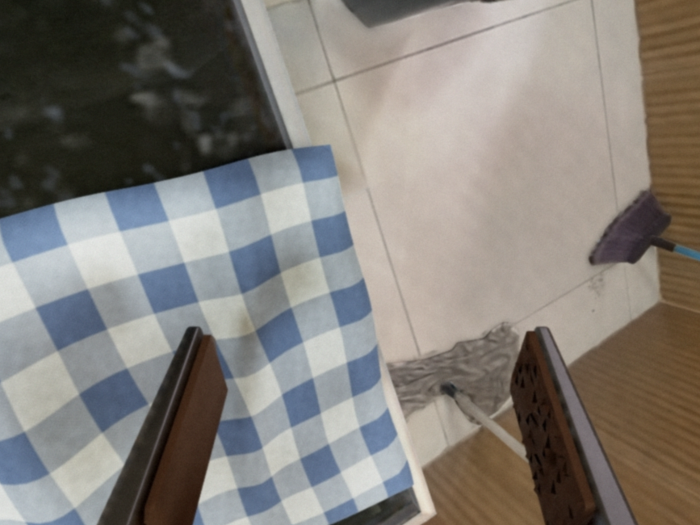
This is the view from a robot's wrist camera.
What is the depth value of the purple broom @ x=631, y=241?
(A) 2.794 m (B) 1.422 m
(B)
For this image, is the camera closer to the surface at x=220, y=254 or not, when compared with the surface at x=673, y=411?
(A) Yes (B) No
(A)
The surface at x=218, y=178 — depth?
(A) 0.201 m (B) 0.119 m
(A)
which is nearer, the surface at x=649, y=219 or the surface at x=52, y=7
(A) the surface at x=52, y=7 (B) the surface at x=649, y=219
(A)
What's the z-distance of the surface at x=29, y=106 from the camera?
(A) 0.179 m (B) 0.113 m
(A)
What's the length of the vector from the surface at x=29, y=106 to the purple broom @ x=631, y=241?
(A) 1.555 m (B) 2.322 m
(A)
